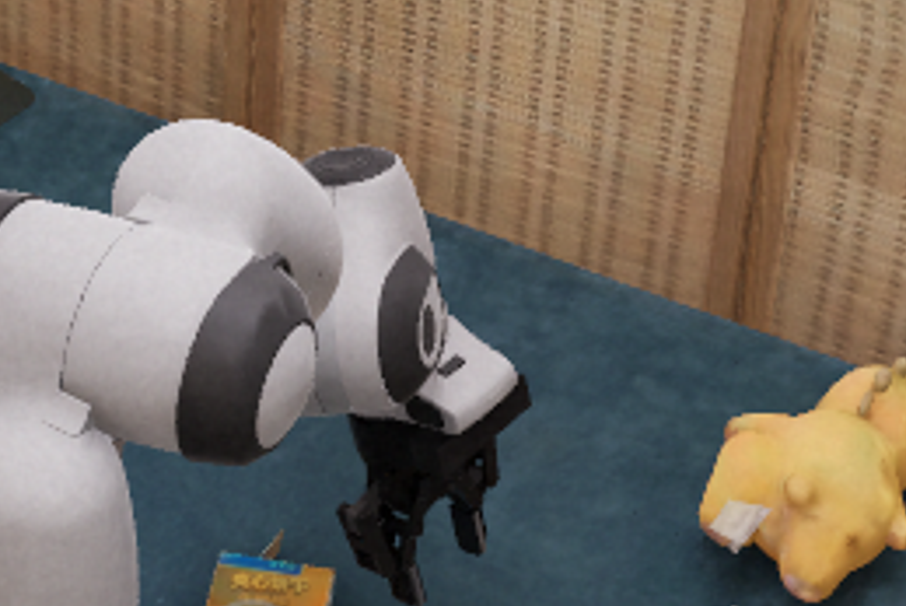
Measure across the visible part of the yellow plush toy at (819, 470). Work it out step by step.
Actual span ≈ 11.9 cm
Endpoints: (798, 417), (858, 566)
Apparent span = √((858 − 798)² + (566 − 417)²) = 161 px
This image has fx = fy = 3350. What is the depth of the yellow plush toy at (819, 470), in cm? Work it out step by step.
Distance from the camera = focal length × actual span ÷ apparent span = 3350 × 11.9 ÷ 161 = 247.6 cm
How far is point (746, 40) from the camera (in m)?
2.875
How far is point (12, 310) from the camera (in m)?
1.718
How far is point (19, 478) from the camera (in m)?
1.682
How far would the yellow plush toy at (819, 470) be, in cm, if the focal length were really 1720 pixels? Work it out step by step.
Distance from the camera = focal length × actual span ÷ apparent span = 1720 × 11.9 ÷ 161 = 127.1 cm
